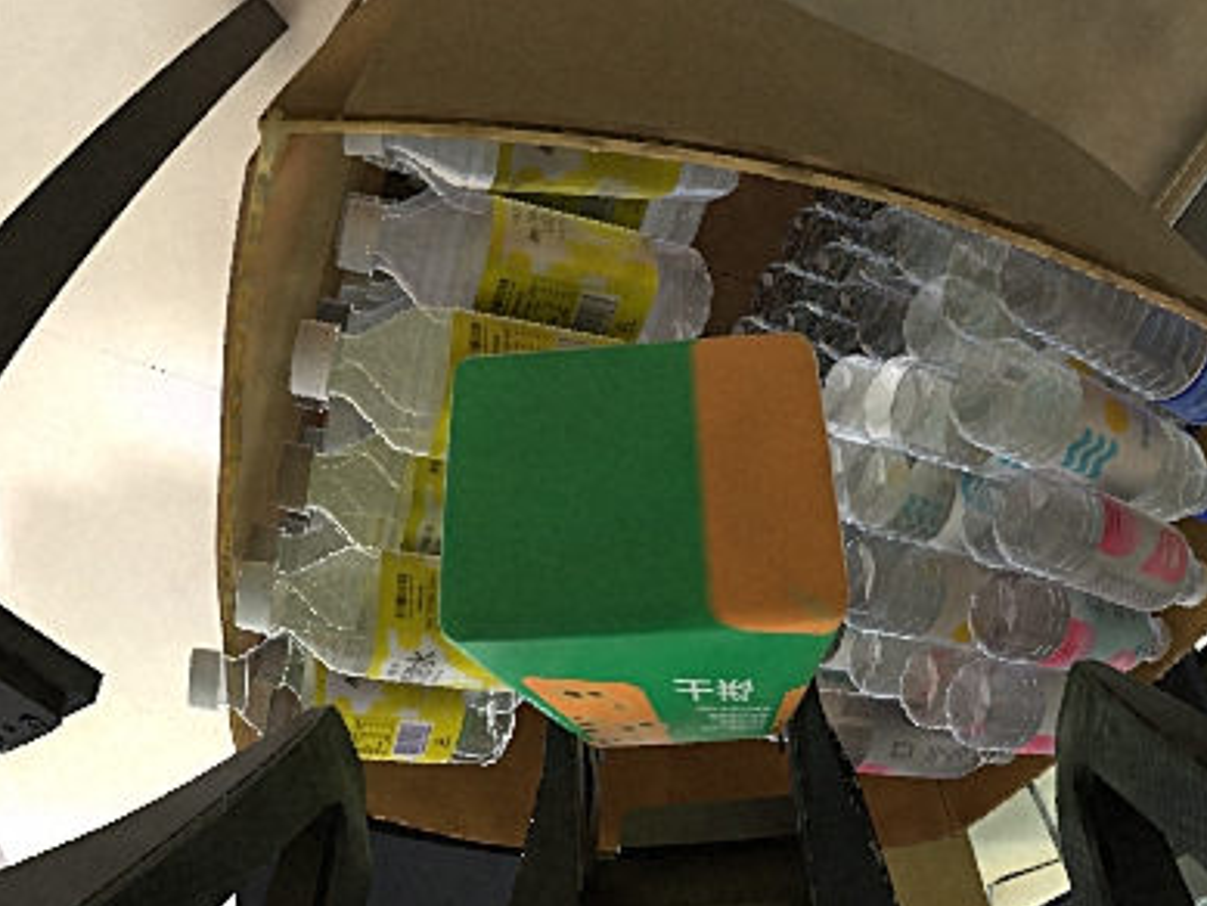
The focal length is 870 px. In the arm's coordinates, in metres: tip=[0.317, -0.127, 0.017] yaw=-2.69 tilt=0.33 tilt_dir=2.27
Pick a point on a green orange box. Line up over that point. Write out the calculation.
Green orange box: at (693, 532)
Going straight down, the gripper lands at: (683, 641)
Error right in the image: about 0.003 m
Error up in the image: about 0.010 m
Image right, in the arm's axes = (cos(yaw), sin(yaw)) = (cos(-2.69), sin(-2.69)) = (-0.900, -0.436)
Image up, in the arm's axes = (-sin(yaw), cos(yaw)) = (0.436, -0.900)
Move = error right * image right + error up * image up = 0.003 * (-0.900, -0.436) + 0.010 * (0.436, -0.900) = (0.002, -0.010) m
New position = tip + move = (0.317, -0.127) + (0.002, -0.010) = (0.319, -0.137) m
Length of the move = sqrt(0.002^2 + (-0.010)^2) = 0.010 m
Lined up before moving (within 0.02 m)? 0.010 < 0.02, so yes
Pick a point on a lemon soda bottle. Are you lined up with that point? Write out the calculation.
Lemon soda bottle: at (507, 249)
Going straight down, the gripper lands at: (683, 641)
Error right in the image: about -0.053 m
Error up in the image: about -0.089 m (as if seen from straight overhead; perspective puts the point's pixel above the landing spot)
Image right, in the arm's axes = (cos(yaw), sin(yaw)) = (cos(-2.69), sin(-2.69)) = (-0.900, -0.436)
Image up, in the arm's axes = (-sin(yaw), cos(yaw)) = (0.436, -0.900)
Move = error right * image right + error up * image up = -0.053 * (-0.900, -0.436) + (-0.089) * (0.436, -0.900) = (0.009, 0.103) m
New position = tip + move = (0.317, -0.127) + (0.009, 0.103) = (0.326, -0.024) m
Length of the move = sqrt(0.009^2 + 0.103^2) = 0.103 m
Lined up (within 0.02 m)? 0.103 >= 0.02, so no
